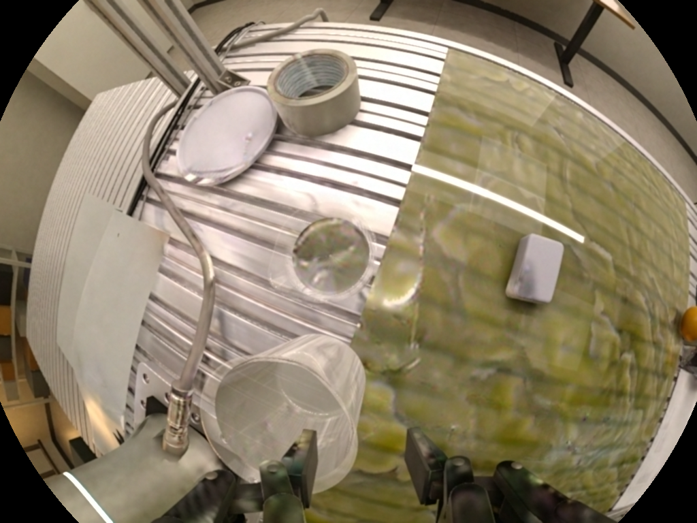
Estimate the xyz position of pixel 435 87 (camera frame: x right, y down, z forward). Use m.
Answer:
(0.110, -0.221, 0.265)

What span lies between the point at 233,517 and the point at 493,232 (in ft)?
0.935

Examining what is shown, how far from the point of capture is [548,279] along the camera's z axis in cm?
19.8

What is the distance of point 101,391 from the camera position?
219mm

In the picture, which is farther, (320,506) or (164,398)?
(164,398)

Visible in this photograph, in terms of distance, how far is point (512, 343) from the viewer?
0.215m

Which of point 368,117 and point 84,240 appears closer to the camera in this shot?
point 368,117

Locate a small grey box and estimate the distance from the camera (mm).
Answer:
(530, 280), 200 mm

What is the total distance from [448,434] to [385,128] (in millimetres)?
338

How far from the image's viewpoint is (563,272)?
0.712 feet

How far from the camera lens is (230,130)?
0.901 ft

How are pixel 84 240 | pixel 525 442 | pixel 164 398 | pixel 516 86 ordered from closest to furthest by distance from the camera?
pixel 525 442
pixel 164 398
pixel 516 86
pixel 84 240

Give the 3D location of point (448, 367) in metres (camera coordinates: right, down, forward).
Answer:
(0.096, 0.101, 0.221)

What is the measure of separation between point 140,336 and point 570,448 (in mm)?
594

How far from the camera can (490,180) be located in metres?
0.241

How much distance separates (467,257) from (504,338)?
0.091 m

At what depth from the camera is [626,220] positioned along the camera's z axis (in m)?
0.209

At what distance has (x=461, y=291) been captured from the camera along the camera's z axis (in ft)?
0.753

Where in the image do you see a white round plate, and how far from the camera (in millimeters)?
(205,157), 273 millimeters

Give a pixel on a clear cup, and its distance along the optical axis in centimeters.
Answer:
(344, 244), 19.0 centimeters
